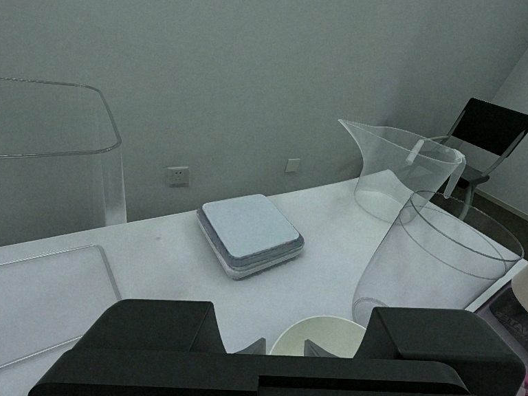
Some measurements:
Query: Compute the up-down displacement of the translucent plastic pitcher from the gripper's pointing axis in the gripper's frame. I need it in cm.
Result: 1.8 cm up.
Query: How far must I translate sideways so my jaws align with the translucent plastic pitcher?
(A) 17.1 cm to the left
(B) 17.1 cm to the right
Result: (B) 17.1 cm to the right
Query: If the end effector travels 13 cm straight along where it's pointed, does it stop short of the translucent plastic pitcher?
(A) Yes
(B) No
Result: (A) Yes
Query: How far apart are the fingertips and the spot at pixel [228, 254]?
(A) 26.3 cm
(B) 9.3 cm
(C) 15.6 cm
(D) 44.1 cm
Result: (C) 15.6 cm
Query: my fingertips and the spot at pixel [281, 335], less than 4 cm apart?
(A) No
(B) Yes
Result: (A) No
